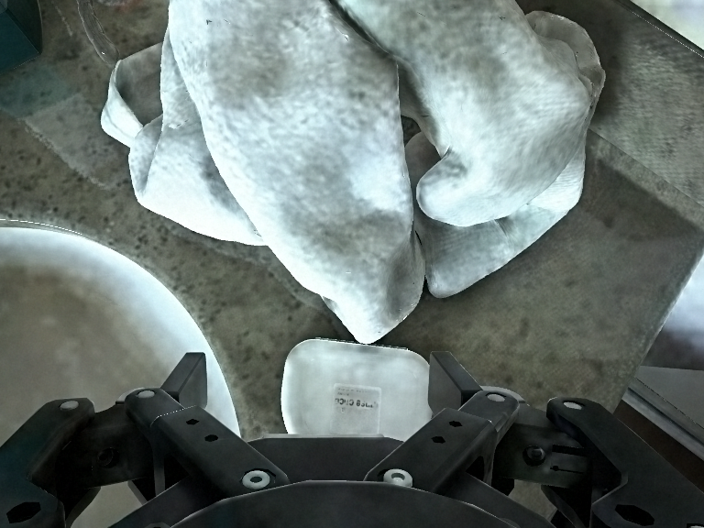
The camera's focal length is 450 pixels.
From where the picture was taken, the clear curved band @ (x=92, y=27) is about 10 in away.
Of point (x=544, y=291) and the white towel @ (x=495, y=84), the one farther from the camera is point (x=544, y=291).
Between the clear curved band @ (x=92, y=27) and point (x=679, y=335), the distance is 22 in.
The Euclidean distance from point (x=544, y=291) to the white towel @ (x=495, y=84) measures 6 in.
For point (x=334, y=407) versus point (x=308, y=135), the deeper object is point (x=334, y=407).
